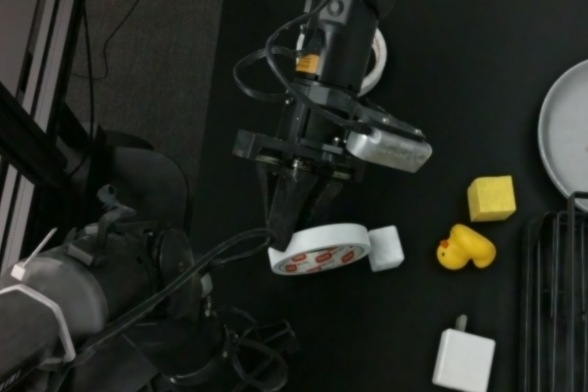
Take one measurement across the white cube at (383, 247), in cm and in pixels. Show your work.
Actual span ≈ 4.1 cm
Edges: (379, 228), (389, 268)
Apparent span = √((389 - 379)² + (268 - 228)²) = 41 px
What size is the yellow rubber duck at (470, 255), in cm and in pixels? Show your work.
Actual span ≈ 4.8 cm
Edges: (444, 240), (487, 265)
Apparent span = √((487 - 444)² + (265 - 240)²) = 50 px
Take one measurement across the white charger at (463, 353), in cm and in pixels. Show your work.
Actual span ≈ 5.0 cm
Edges: (438, 348), (492, 359)
Apparent span = √((492 - 438)² + (359 - 348)²) = 55 px
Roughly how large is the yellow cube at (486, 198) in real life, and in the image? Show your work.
Actual span ≈ 4.7 cm
Edges: (468, 200), (514, 197)
Apparent span = √((514 - 468)² + (200 - 197)²) = 46 px
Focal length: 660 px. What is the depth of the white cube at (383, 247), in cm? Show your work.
Depth = focal length · actual span / apparent span = 660 · 4.1 / 41 = 66.0 cm
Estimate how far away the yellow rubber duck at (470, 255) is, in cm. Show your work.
Depth = focal length · actual span / apparent span = 660 · 4.8 / 50 = 63.4 cm
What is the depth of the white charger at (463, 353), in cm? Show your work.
Depth = focal length · actual span / apparent span = 660 · 5.0 / 55 = 60.0 cm
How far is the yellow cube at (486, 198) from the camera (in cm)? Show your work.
Depth = focal length · actual span / apparent span = 660 · 4.7 / 46 = 67.4 cm
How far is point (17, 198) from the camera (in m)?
0.658
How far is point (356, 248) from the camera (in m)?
0.621
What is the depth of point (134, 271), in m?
0.350
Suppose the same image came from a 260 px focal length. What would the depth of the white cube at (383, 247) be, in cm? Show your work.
Depth = focal length · actual span / apparent span = 260 · 4.1 / 41 = 26.0 cm
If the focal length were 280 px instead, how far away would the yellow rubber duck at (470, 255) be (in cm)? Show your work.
Depth = focal length · actual span / apparent span = 280 · 4.8 / 50 = 26.9 cm
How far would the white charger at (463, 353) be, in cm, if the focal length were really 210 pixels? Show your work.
Depth = focal length · actual span / apparent span = 210 · 5.0 / 55 = 19.1 cm
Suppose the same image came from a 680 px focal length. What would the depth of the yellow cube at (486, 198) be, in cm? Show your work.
Depth = focal length · actual span / apparent span = 680 · 4.7 / 46 = 69.5 cm
